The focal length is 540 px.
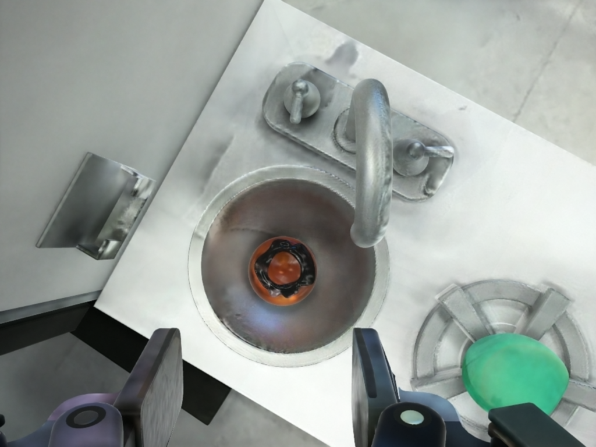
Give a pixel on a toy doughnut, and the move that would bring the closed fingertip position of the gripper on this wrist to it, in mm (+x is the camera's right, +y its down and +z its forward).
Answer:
(275, 266), offset (-11, 1, 322)

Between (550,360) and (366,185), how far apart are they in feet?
0.632

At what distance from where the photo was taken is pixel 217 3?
1.239 ft

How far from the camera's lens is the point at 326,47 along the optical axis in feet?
1.464

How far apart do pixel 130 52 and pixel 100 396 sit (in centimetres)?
23.6

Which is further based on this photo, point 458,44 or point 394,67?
point 458,44

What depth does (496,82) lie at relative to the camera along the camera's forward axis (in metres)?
0.876

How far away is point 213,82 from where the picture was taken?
0.451m

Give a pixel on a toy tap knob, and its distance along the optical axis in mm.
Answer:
(414,162), 392 mm

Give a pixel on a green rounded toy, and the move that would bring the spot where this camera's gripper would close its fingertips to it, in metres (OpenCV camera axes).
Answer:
(495,361), offset (0.142, 0.057, 0.220)

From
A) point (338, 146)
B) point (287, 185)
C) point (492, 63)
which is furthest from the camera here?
point (492, 63)

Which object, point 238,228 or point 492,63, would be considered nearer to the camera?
point 238,228

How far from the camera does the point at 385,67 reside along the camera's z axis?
17.42 inches

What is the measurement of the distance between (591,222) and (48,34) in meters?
0.400

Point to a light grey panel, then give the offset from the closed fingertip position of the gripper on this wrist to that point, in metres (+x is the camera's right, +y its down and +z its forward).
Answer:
(63, 303), offset (-0.163, 0.022, 0.249)

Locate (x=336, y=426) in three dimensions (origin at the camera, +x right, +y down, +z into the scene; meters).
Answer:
(0.031, 0.163, 0.434)

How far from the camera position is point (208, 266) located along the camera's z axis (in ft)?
1.491

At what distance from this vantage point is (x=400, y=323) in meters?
0.434

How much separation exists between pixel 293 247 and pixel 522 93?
0.592 meters

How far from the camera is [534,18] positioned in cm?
87.6

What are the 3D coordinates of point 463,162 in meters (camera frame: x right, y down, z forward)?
(0.134, -0.050, 0.436)
